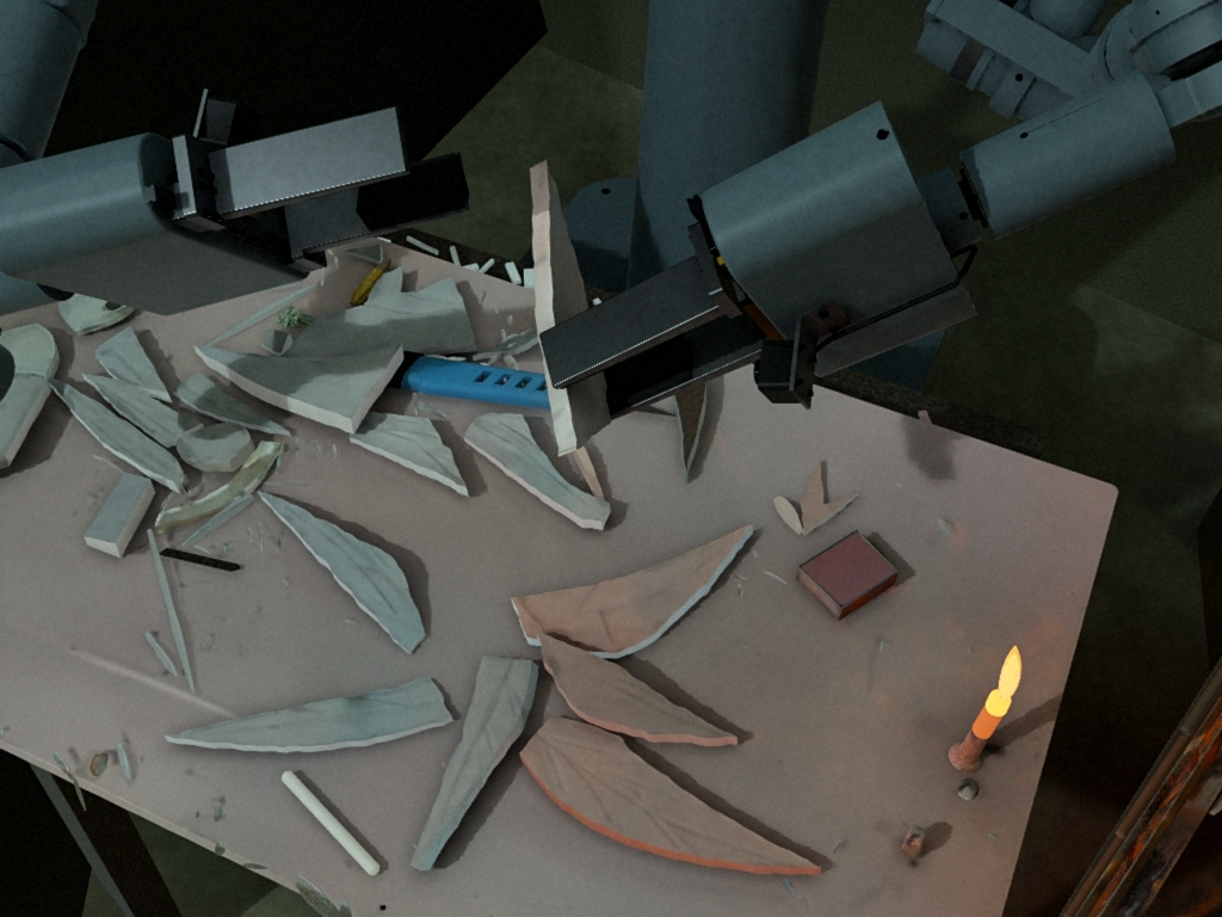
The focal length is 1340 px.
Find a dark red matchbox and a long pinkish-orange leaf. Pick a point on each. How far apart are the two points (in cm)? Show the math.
Dark red matchbox: pixel (837, 586), depth ≈ 82.4 cm
Long pinkish-orange leaf: pixel (630, 619), depth ≈ 80.6 cm
Difference in the image plane ≈ 12.9 cm
Depth difference = 82.4 − 80.6 = 1.8 cm
Distance = √(difference in the image plane² + depth difference²) = √(12.9² + 1.8²) = 13.0 cm
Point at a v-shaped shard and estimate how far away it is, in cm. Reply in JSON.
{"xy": [809, 508], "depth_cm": 87.9}
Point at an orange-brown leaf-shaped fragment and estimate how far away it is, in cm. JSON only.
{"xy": [624, 802], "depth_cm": 72.6}
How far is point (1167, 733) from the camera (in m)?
1.61
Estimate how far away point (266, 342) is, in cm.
96.4
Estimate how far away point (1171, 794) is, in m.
0.71
